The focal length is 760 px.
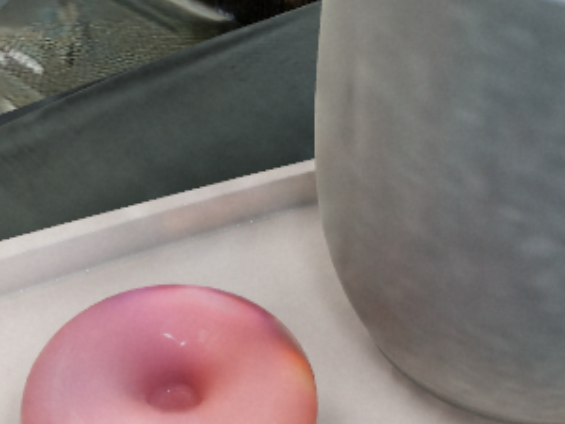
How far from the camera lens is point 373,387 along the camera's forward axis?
189mm

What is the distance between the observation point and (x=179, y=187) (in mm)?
251

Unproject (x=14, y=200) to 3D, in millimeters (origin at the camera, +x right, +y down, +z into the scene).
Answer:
(-81, -4, 236)

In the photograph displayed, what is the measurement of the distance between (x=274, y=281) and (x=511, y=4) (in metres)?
0.124

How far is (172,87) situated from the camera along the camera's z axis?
12.05 inches

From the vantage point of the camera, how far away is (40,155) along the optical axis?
0.257 meters

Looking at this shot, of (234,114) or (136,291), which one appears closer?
(136,291)

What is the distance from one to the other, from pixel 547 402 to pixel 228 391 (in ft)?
0.218

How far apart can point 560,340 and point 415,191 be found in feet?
0.129

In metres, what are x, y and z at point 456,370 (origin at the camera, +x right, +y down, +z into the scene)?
(0.037, 0.033, 0.161)

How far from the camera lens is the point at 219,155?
0.885ft

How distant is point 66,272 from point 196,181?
61mm

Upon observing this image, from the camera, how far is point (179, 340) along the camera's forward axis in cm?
16.2

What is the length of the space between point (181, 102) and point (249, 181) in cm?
7.5

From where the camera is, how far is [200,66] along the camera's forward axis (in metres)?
0.324

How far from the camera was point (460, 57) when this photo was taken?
0.118 m

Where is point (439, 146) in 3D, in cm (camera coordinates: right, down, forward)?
(2.7, -1.1, 12.9)

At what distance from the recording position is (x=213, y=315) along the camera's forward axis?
0.165m

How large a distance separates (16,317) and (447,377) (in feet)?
0.348
